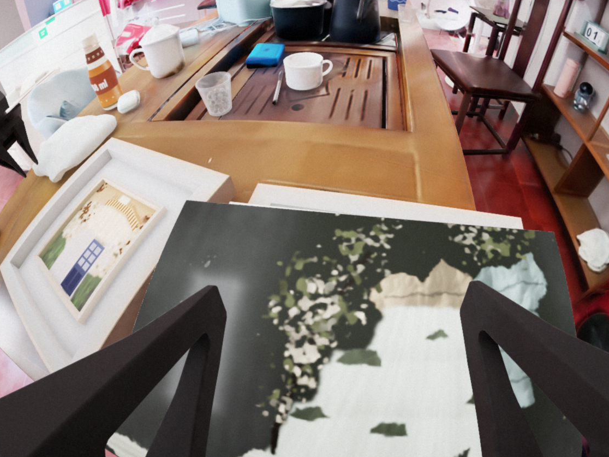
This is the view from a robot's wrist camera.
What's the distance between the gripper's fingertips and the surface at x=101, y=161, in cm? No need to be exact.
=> About 42 cm.
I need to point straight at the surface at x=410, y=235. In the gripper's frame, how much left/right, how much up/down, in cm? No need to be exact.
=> 5 cm to the right, 4 cm down.
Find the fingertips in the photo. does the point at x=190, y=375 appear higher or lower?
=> Lower.
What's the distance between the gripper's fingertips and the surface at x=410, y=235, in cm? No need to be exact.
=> About 12 cm.
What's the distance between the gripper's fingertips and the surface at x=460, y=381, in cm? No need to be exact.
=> About 11 cm.
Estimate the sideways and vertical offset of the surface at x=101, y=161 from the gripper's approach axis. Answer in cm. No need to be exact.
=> 34 cm to the left, 3 cm down.
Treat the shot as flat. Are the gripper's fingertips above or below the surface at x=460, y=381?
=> Above.
